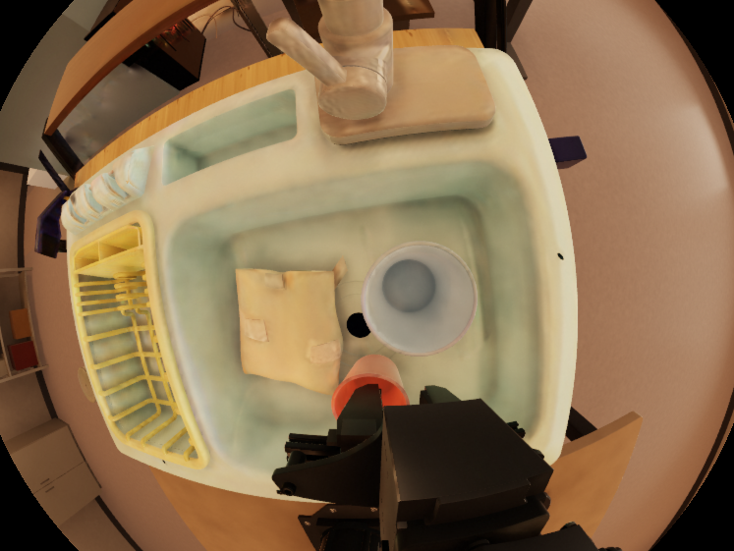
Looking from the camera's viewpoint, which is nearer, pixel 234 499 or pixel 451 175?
pixel 451 175

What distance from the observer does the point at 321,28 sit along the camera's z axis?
70 millimetres

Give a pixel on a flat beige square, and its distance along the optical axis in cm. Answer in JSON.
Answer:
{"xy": [300, 329], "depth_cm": 16.9}

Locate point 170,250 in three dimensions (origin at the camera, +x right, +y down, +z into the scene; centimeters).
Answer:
(-12.0, -1.5, 13.8)

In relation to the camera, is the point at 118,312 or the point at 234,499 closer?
the point at 118,312

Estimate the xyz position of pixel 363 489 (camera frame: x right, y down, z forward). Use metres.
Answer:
(-0.001, 0.072, 0.073)

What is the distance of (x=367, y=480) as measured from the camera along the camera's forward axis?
73 mm

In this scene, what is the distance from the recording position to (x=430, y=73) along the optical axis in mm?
108

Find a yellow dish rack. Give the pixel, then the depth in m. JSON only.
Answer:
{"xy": [118, 259], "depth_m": 0.137}

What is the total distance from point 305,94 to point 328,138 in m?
0.03

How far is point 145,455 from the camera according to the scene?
150 millimetres

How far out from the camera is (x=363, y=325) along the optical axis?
0.21 m

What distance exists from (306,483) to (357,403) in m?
0.05

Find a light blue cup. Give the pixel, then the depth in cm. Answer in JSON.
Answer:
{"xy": [411, 298], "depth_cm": 17.9}

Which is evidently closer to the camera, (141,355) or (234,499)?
(141,355)

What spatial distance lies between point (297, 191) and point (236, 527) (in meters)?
0.50

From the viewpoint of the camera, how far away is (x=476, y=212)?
172mm

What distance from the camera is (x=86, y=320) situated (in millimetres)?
151

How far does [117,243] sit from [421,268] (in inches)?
8.92

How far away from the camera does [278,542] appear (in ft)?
0.87
